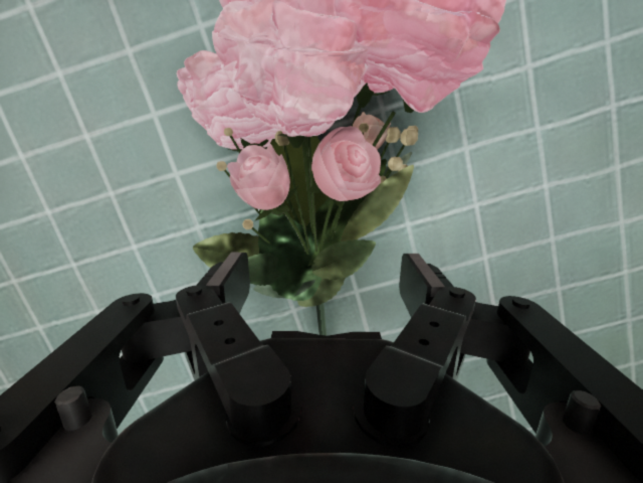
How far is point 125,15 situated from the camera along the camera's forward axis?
0.639 ft

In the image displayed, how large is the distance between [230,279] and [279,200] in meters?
0.042

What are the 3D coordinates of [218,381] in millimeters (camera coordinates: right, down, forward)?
(-21, 28, 64)

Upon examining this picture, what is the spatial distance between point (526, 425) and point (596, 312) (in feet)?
0.358

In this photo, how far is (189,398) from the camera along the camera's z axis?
6.7 cm

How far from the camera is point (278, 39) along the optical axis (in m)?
0.099

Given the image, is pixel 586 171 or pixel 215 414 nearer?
pixel 215 414

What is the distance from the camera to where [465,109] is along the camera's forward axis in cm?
20.6

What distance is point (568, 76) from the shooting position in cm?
20.2

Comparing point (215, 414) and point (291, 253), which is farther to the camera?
point (291, 253)

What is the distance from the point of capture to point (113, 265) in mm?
233

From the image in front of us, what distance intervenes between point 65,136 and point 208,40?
0.380 feet

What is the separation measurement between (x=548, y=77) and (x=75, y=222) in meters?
0.335

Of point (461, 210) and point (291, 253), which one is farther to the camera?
point (461, 210)

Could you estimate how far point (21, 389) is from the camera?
6.7cm

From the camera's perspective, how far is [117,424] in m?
0.085

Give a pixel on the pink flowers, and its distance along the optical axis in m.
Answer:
(310, 227), 0.184 m

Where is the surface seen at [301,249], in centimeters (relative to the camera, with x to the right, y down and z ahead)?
(-1.2, 0.4, 18.6)
